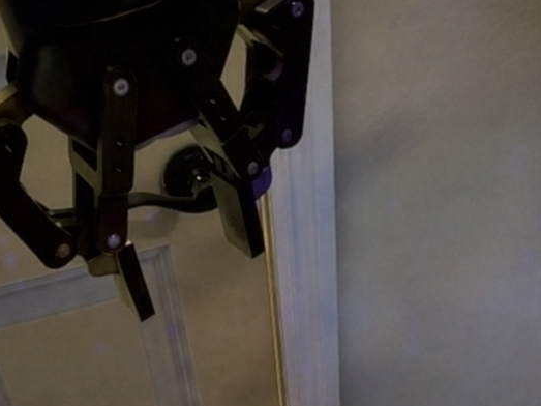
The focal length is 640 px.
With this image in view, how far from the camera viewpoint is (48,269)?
612mm

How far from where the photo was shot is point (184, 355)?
28.66 inches

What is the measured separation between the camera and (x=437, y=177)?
725 mm

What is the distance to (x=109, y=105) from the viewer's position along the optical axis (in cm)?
20.1

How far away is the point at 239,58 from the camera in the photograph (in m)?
0.583

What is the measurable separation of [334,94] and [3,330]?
0.407m

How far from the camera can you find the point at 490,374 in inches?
36.16

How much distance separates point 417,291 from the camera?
0.797 m

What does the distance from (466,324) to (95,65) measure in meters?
0.745

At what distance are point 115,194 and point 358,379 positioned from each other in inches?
26.77

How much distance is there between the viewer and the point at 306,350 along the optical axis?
0.771 meters

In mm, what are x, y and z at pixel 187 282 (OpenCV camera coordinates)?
(-89, 85, 677)

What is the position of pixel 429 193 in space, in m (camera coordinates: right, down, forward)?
(0.169, -0.010, 0.731)

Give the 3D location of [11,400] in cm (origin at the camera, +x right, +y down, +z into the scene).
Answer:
(-28.5, 21.8, 67.0)

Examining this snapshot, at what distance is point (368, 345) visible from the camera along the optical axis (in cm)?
81.3
